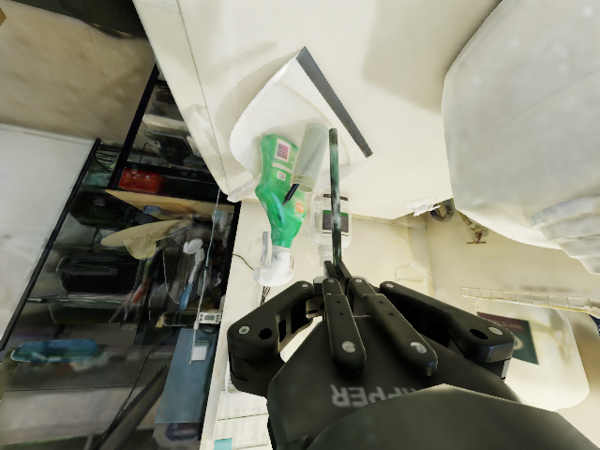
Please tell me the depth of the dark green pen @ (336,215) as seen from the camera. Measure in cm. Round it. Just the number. 16
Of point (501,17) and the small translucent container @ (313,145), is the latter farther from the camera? yes
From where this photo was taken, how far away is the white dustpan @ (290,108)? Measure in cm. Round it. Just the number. 27
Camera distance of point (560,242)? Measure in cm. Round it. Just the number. 12
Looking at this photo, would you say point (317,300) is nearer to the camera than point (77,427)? yes
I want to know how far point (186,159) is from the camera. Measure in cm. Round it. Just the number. 114
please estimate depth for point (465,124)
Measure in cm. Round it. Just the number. 17
